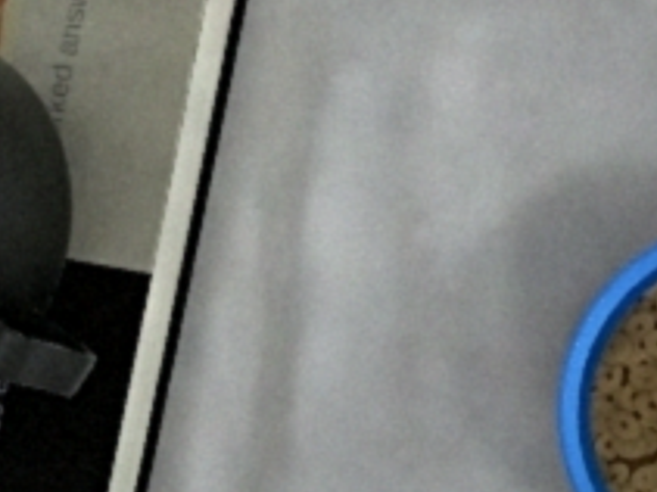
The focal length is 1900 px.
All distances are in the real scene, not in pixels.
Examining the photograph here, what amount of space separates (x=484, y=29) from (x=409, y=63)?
0.95 inches

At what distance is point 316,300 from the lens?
56.5cm

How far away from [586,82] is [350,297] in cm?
9.3

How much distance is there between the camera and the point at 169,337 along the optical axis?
0.583 meters

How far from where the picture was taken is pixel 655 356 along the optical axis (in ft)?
1.654

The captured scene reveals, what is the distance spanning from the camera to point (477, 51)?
1.844 feet

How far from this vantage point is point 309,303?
565mm

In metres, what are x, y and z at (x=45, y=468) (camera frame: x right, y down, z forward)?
(-0.084, 0.066, 0.560)

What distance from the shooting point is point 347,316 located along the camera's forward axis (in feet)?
1.854

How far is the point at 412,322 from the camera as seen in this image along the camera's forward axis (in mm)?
558

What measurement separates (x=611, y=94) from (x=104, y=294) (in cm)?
15.9

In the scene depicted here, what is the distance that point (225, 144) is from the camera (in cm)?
59.1

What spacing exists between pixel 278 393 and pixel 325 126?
0.268 ft

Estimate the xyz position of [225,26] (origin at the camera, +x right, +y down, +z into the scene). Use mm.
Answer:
(-32, -68, 591)

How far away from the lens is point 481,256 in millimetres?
554

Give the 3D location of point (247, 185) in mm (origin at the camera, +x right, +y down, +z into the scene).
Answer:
(-25, -19, 585)

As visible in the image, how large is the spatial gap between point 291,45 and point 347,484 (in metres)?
0.136
